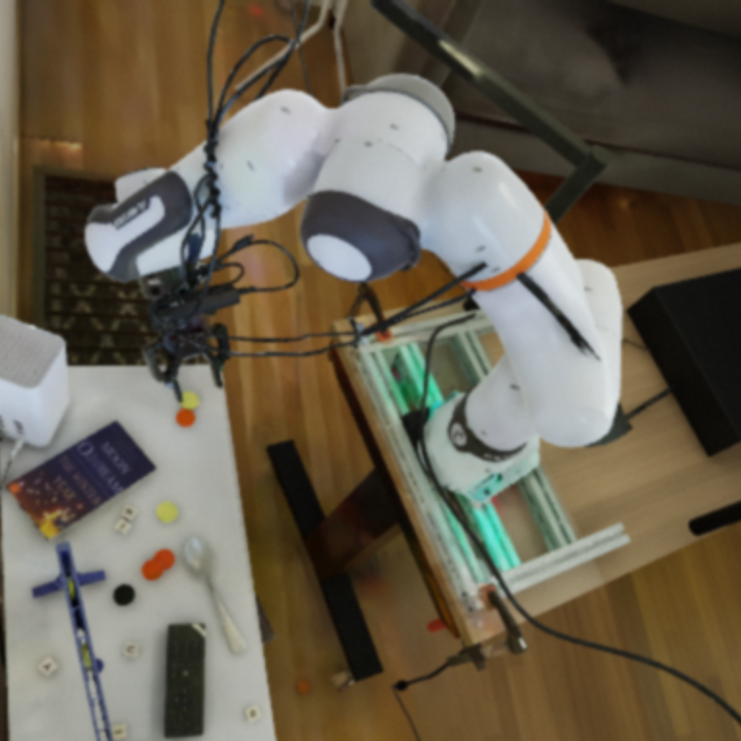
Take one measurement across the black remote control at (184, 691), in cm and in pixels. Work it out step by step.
True size ~ 16.0 cm
Edge pixels: (184, 622), (184, 737)
Size in the image = 737 - 622 = 115 px
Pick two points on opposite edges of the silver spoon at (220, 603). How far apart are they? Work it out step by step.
True size ~ 19.3 cm
Edge pixels: (189, 540), (244, 649)
Size in the image = sqrt((244 - 189)**2 + (649 - 540)**2) = 122 px
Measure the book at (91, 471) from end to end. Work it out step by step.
True size ~ 19.2 cm
Edge pixels: (25, 514), (135, 443)
Size in the image = sqrt((135 - 25)**2 + (514 - 443)**2) = 131 px
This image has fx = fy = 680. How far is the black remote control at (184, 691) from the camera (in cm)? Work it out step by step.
Depth = focal length * true size / size in the image = 680 * 16.0 / 115 = 94.6 cm
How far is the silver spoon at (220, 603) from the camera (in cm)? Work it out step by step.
Depth = focal length * true size / size in the image = 680 * 19.3 / 122 = 107.6 cm
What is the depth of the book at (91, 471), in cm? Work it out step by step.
Depth = focal length * true size / size in the image = 680 * 19.2 / 131 = 99.7 cm
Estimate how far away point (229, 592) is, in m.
1.095
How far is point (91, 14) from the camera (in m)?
2.225
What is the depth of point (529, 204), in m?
0.663
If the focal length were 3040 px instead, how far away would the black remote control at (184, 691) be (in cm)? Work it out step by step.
Depth = focal length * true size / size in the image = 3040 * 16.0 / 115 = 423.0 cm
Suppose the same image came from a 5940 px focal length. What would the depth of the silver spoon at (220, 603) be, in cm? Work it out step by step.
Depth = focal length * true size / size in the image = 5940 * 19.3 / 122 = 939.7 cm
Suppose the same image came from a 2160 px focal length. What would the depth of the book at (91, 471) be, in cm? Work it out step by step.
Depth = focal length * true size / size in the image = 2160 * 19.2 / 131 = 316.6 cm
